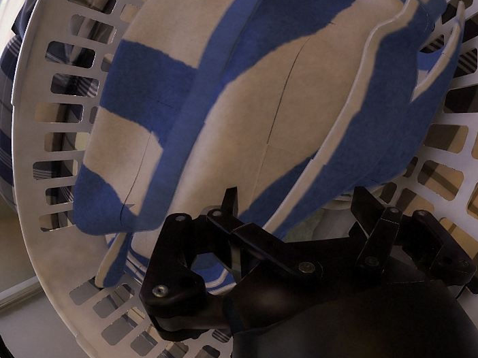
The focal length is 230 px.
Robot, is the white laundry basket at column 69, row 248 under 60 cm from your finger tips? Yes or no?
yes
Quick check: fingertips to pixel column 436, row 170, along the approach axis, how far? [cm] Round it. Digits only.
4
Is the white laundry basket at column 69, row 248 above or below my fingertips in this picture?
below
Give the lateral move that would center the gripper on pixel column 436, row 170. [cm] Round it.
18 right
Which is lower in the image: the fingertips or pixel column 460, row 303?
pixel column 460, row 303
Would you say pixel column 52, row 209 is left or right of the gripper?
left
